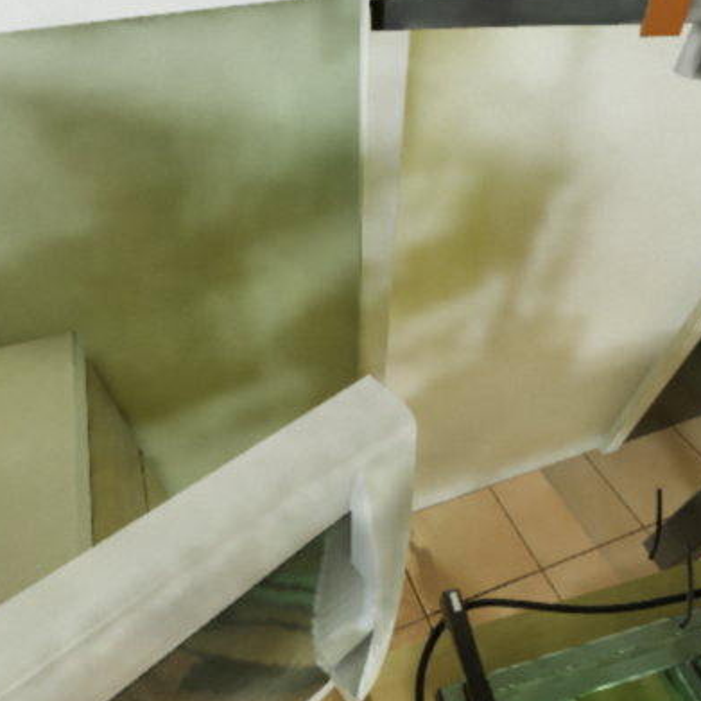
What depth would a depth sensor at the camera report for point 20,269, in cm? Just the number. 56.2
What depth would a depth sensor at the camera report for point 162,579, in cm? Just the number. 11.2
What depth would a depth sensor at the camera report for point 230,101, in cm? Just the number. 53.1
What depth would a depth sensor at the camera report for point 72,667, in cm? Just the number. 10.2
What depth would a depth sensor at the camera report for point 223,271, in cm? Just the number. 65.5
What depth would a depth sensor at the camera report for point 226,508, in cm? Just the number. 12.4
